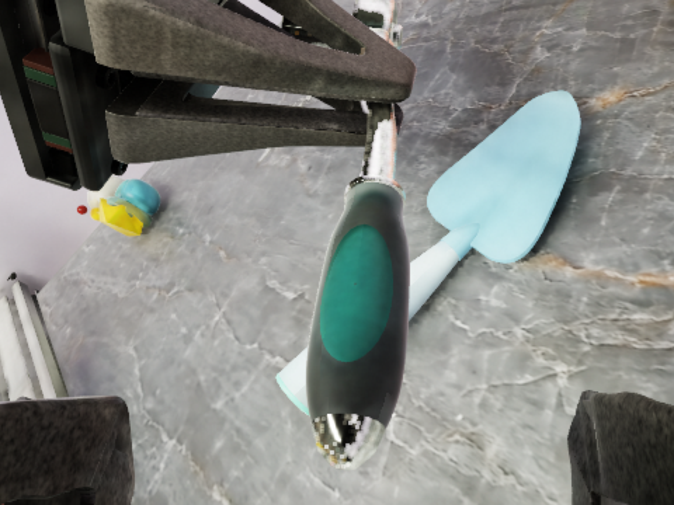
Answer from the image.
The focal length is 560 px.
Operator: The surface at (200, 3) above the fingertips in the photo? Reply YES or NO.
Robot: YES
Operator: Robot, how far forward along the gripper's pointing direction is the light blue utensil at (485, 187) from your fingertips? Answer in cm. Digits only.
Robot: 22.6
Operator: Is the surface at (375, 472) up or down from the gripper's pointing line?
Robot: down
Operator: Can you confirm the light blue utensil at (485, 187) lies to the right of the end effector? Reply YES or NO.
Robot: YES
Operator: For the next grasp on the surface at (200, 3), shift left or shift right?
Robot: left
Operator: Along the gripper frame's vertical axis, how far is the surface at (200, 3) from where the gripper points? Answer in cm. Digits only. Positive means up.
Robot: 7.1
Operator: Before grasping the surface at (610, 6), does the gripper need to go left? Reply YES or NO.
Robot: NO
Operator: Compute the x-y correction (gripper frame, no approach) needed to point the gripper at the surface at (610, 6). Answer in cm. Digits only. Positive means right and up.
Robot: (12.1, 12.1)
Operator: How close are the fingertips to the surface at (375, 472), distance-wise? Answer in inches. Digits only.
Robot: 7.4
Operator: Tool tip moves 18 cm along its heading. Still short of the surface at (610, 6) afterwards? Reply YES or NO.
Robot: YES
